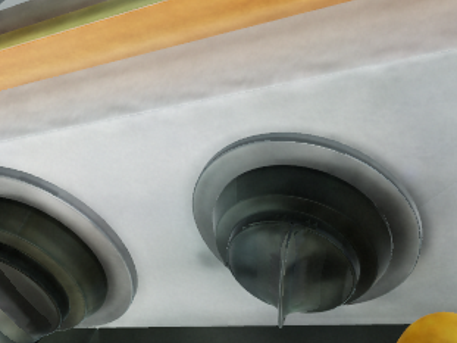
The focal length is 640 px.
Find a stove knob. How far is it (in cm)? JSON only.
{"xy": [293, 242], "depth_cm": 12.0}
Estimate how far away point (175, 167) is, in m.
0.139
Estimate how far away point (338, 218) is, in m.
0.121
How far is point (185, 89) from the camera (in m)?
0.129
